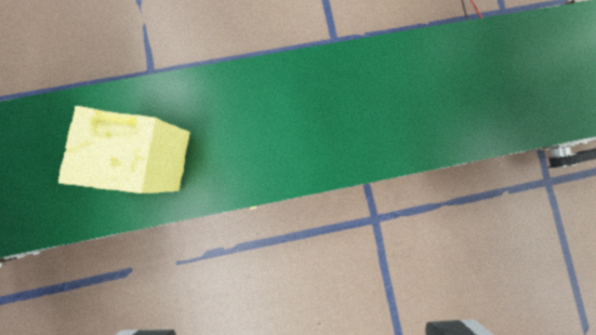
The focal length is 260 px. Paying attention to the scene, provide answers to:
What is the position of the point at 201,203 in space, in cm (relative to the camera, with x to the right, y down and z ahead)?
(-9.2, 3.5, 26.0)

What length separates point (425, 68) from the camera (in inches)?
10.30

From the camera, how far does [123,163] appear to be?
8.07 inches

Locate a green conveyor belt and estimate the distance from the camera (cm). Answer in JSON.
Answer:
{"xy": [469, 86], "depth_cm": 25.9}

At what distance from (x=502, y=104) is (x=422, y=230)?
0.559 feet

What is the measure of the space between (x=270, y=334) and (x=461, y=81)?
0.363 metres

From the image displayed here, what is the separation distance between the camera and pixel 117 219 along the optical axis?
0.262 meters

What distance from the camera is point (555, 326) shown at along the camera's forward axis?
309 millimetres

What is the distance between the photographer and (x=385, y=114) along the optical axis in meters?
0.261

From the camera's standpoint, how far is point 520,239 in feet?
1.037

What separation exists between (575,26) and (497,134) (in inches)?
6.08

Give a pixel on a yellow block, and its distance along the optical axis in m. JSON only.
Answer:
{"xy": [133, 141], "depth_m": 0.205}

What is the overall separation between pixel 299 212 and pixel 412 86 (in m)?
0.195

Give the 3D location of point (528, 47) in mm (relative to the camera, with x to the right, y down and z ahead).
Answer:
(249, -131, 260)

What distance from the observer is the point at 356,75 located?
0.263 metres

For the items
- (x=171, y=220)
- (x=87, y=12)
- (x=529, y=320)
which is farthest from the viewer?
(x=87, y=12)

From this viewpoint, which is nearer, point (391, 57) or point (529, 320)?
point (391, 57)

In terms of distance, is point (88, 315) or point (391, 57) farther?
point (88, 315)

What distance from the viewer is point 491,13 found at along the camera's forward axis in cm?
33.4
